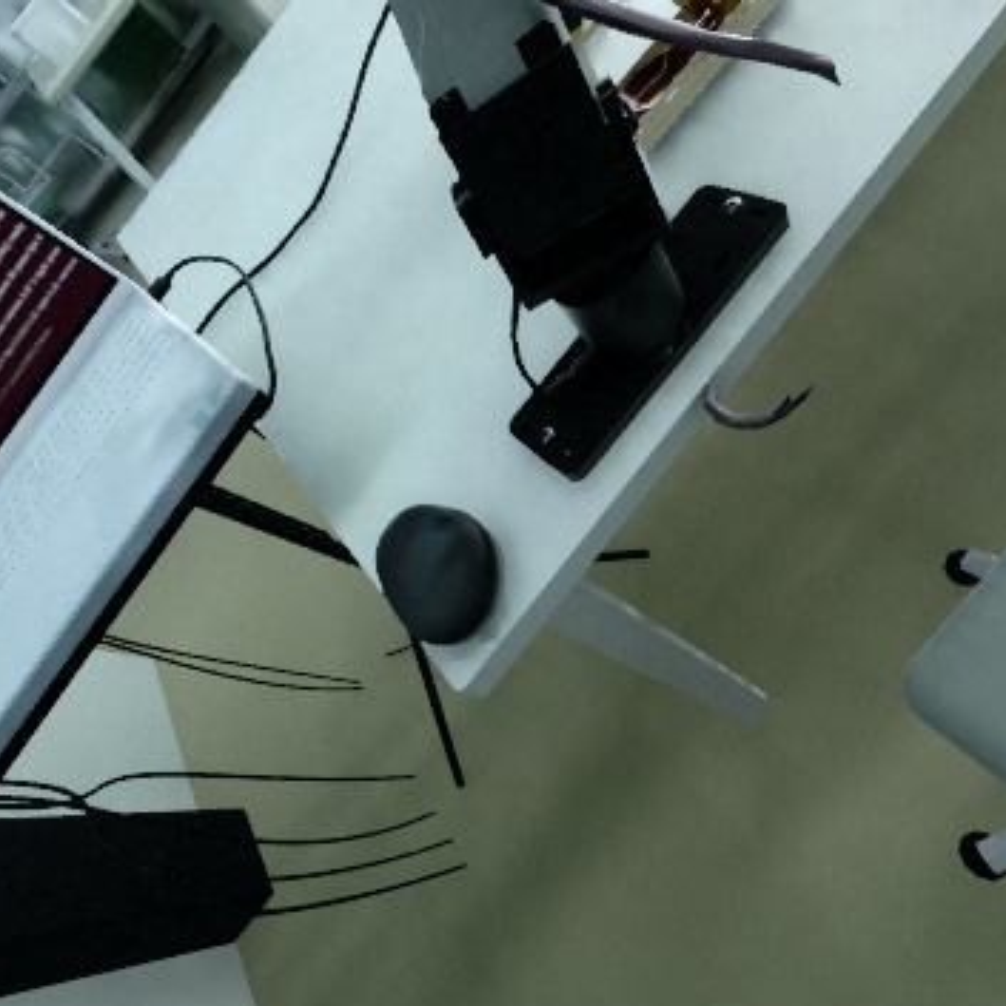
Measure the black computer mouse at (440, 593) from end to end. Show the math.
Physical size: about 8.4 cm
Edge pixels: (440, 505), (440, 646)
Size in the image = 646 - 505 = 141 px
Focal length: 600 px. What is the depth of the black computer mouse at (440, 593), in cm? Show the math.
Distance = focal length * physical size / size in the image = 600 * 8.4 / 141 = 35.7 cm
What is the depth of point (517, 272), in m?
0.304
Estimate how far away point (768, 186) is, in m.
0.364
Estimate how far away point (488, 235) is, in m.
0.296
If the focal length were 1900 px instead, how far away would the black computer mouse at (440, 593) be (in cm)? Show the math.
Distance = focal length * physical size / size in the image = 1900 * 8.4 / 141 = 113.2 cm
